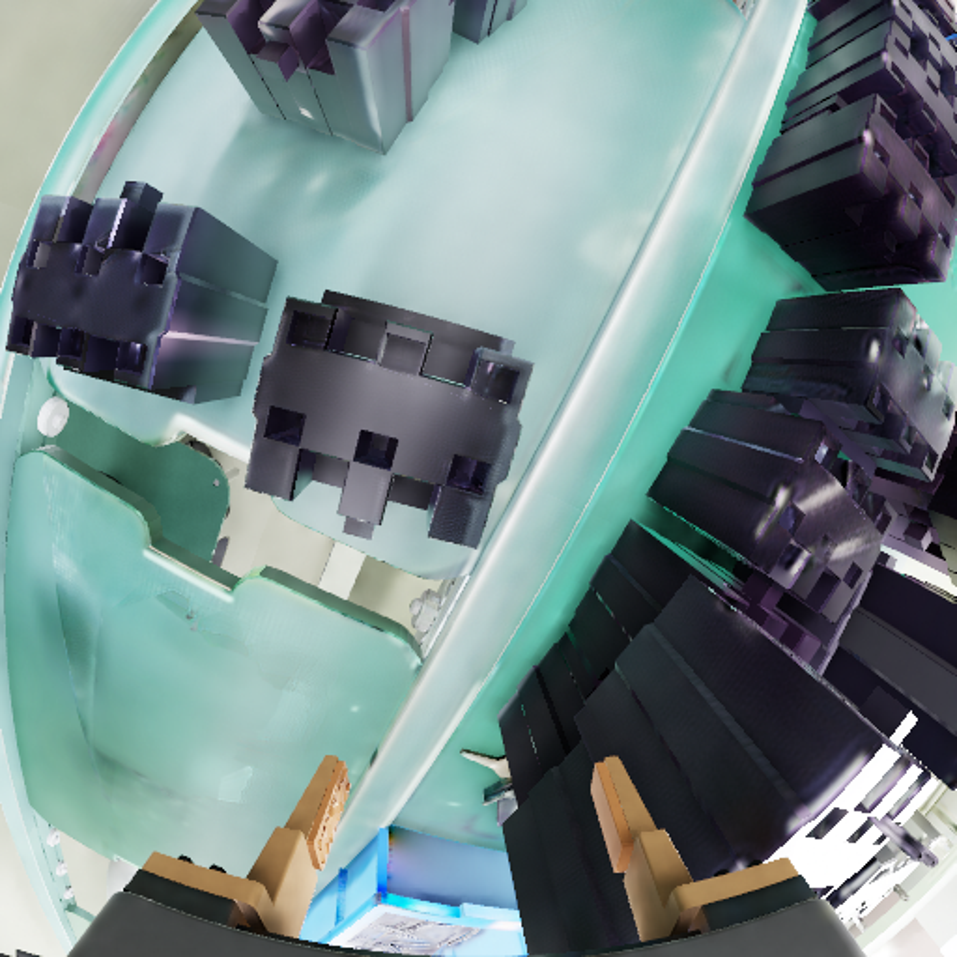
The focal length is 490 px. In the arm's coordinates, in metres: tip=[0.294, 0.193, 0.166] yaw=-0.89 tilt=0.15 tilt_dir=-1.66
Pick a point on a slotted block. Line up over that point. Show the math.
Slotted block: pixel (199, 305)
Going straight down, the gripper lands at: (441, 536)
Error right in the image ≈ -0.117 m
Error up in the image ≈ 0.150 m
Image right, in the arm's axes = (cos(yaw), sin(yaw)) = (cos(-0.89), sin(-0.89)) = (0.629, -0.777)
Image up, in the arm's axes = (-sin(yaw), cos(yaw)) = (0.777, 0.629)
Move = error right · image right + error up · image up = -0.117 · (0.629, -0.777) + 0.150 · (0.777, 0.629) = (0.043, 0.185) m
New position = tip + move = (0.294, 0.193) + (0.043, 0.185) = (0.337, 0.378) m
Distance to move = √(0.043² + 0.185²) = 0.190 m
Already lined up (within 0.02 m)? 0.190 ≥ 0.02, so no
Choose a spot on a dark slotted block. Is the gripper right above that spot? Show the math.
Dark slotted block: pixel (354, 371)
Going straight down, the gripper lands at: (441, 536)
Error right in the image ≈ -0.036 m
Error up in the image ≈ 0.114 m
Image right, in the arm's axes = (cos(yaw), sin(yaw)) = (cos(-0.89), sin(-0.89)) = (0.629, -0.777)
Image up, in the arm's axes = (-sin(yaw), cos(yaw)) = (0.777, 0.629)
Move = error right · image right + error up · image up = -0.036 · (0.629, -0.777) + 0.114 · (0.777, 0.629) = (0.066, 0.100) m
New position = tip + move = (0.294, 0.193) + (0.066, 0.100) = (0.360, 0.293) m
Distance to move = √(0.066² + 0.100²) = 0.120 m
Lined up (within 0.02 m)? 0.120 ≥ 0.02, so no
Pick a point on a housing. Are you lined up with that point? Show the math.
Housing: pixel (825, 221)
Going straight down, the gripper lands at: (441, 536)
Error right in the image ≈ 0.257 m
Error up in the image ≈ 0.231 m
Image right, in the arm's axes = (cos(yaw), sin(yaw)) = (cos(-0.89), sin(-0.89)) = (0.629, -0.777)
Image up, in the arm's axes = (-sin(yaw), cos(yaw)) = (0.777, 0.629)
Move = error right · image right + error up · image up = 0.257 · (0.629, -0.777) + 0.231 · (0.777, 0.629) = (0.341, -0.054) m
New position = tip + move = (0.294, 0.193) + (0.341, -0.054) = (0.635, 0.139) m
Distance to move = √(0.341² + (-0.054)²) = 0.345 m
Lined up (within 0.02 m)? 0.345 ≥ 0.02, so no
